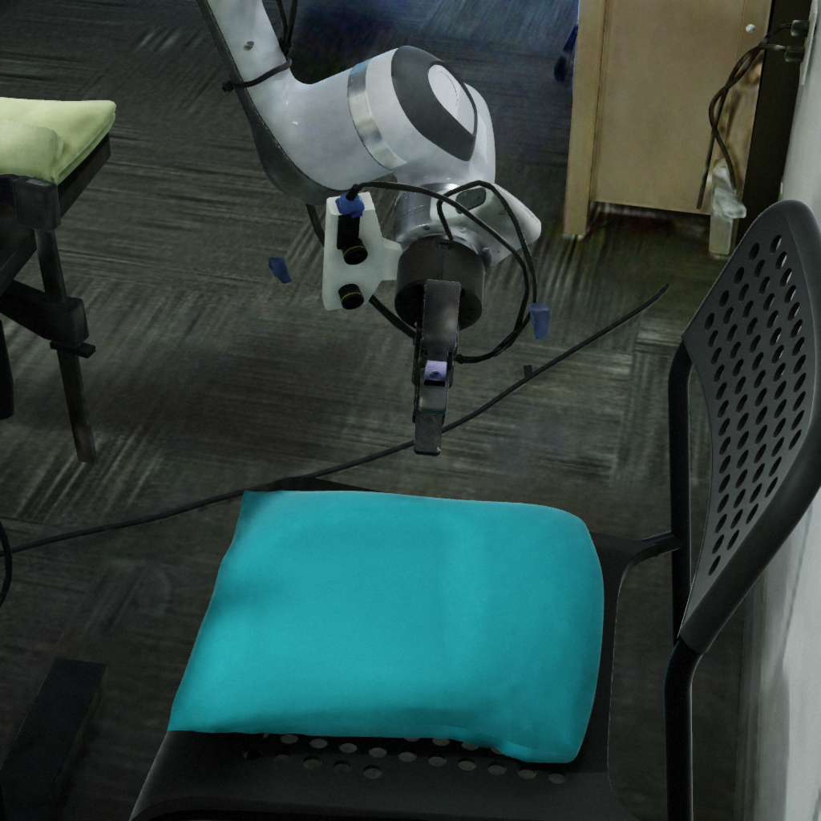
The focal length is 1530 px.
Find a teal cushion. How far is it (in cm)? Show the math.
Position in the image: (395, 619)
Endpoints: (209, 605), (601, 639)
Size in pixels = √((601 - 209)² + (639 - 605)²) = 393 px
True size ≈ 29.0 cm
Depth = focal length · true size / size in pixels = 1530 · 29.0 / 393 = 112.9 cm
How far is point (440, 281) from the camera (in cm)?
121.9
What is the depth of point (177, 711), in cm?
106.9
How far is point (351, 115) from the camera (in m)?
1.278
